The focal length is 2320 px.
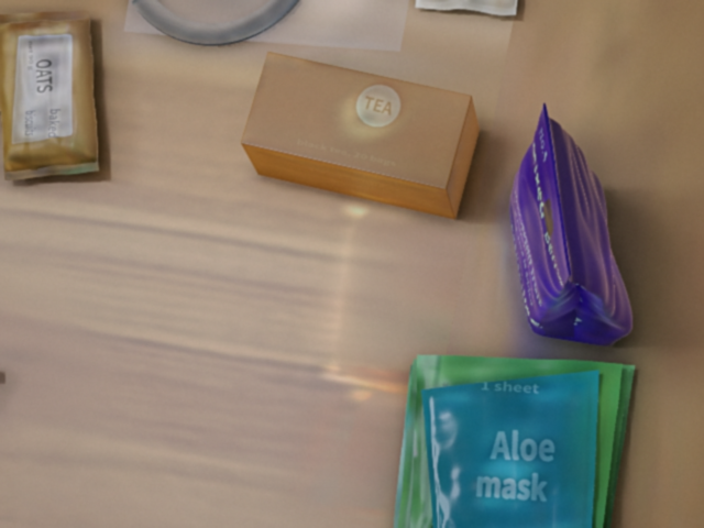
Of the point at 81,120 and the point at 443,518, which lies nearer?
the point at 443,518

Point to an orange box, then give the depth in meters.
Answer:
(342, 144), 1.599 meters

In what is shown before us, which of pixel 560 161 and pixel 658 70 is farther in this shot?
pixel 658 70

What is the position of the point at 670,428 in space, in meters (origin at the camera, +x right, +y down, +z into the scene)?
(0.219, 0.113, 1.596)

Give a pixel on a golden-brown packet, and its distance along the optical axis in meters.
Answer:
[40, 91], 1.686 meters

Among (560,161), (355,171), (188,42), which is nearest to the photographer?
(560,161)

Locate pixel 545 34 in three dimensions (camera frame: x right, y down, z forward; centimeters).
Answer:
(14.0, -16.6, 168.1)

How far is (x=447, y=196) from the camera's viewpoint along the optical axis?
1.596 metres

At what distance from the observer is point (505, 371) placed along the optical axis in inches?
62.79

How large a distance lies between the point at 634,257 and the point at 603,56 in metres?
0.152

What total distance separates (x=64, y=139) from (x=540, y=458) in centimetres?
41.5

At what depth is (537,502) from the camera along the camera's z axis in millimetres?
1559

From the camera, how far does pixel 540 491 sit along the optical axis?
156.1cm

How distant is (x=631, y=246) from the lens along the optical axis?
163.2cm

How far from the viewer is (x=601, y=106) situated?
1.661m

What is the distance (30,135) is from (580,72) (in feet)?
1.311

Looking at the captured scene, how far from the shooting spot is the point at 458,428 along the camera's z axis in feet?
5.173

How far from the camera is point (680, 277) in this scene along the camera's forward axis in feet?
5.321

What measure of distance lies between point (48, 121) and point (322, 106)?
0.211 meters
